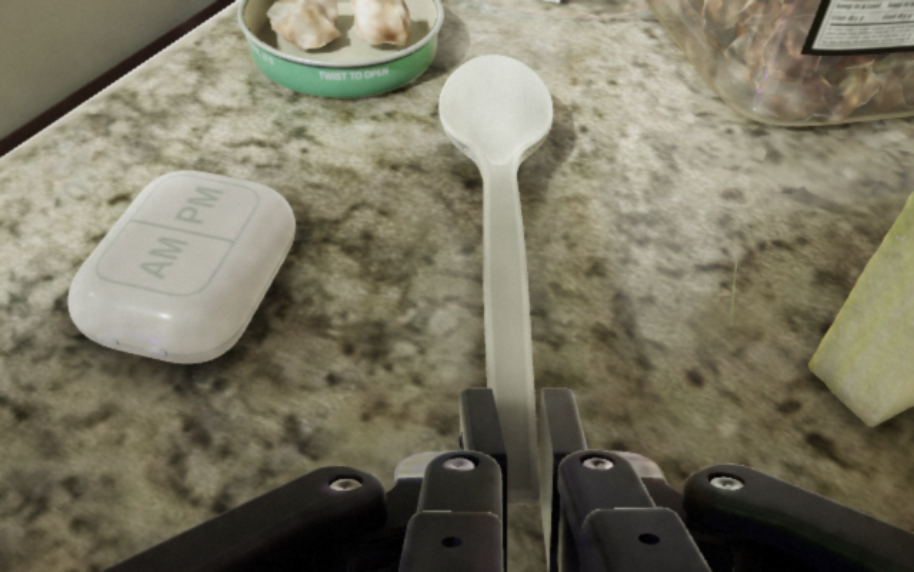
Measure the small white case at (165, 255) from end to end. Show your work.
True span ≈ 4.3 cm
Edge pixels: (113, 226), (258, 307)
Span in the image = √((258 - 113)² + (307 - 226)²) = 166 px
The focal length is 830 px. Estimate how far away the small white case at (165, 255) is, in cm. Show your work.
Distance = focal length · true span / span in the image = 830 · 4.3 / 166 = 21.5 cm
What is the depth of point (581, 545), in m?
0.109
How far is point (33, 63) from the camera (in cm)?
165.7
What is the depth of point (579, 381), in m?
0.211
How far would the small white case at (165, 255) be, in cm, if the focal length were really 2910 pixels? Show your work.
Distance = focal length · true span / span in the image = 2910 · 4.3 / 166 = 75.4 cm
